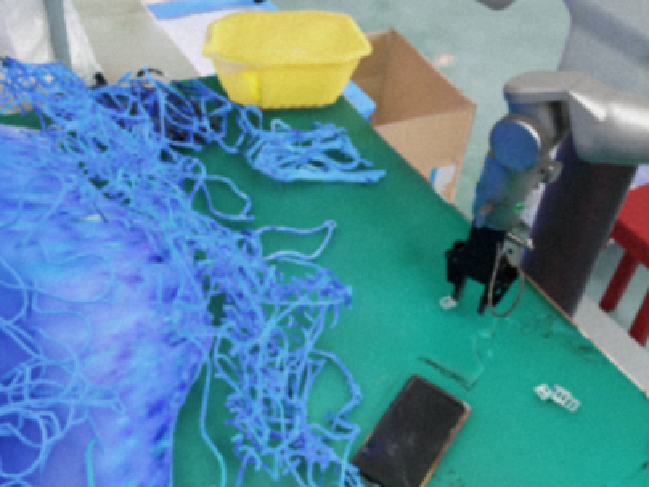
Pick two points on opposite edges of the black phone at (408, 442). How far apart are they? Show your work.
True size ≈ 7.8 cm
Edges: (378, 422), (438, 461)
Apparent size = √((438 - 378)² + (461 - 422)²) = 72 px
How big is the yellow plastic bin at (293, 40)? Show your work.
True size ≈ 24.9 cm
Edges: (212, 62), (359, 58)
Apparent size = √((359 - 212)² + (62 - 58)²) = 147 px
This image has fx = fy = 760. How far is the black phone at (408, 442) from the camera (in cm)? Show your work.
Distance from the camera = focal length · true size / apparent size = 760 · 7.8 / 72 = 82.3 cm
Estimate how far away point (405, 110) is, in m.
2.36
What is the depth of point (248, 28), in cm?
138.9
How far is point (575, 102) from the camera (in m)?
0.73
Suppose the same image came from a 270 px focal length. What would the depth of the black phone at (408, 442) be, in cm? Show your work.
Distance from the camera = focal length · true size / apparent size = 270 · 7.8 / 72 = 29.2 cm
